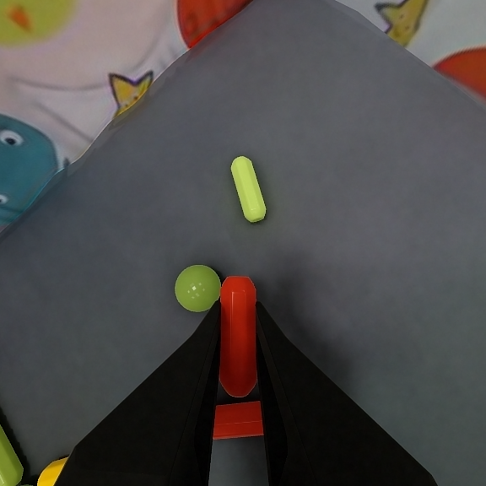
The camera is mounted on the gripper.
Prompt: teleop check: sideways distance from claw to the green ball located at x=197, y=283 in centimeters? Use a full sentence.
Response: To line the gripper up with the green ball located at x=197, y=283, it needs to move 2.8 cm to the left.

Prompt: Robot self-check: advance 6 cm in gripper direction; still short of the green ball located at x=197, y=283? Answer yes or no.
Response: No.

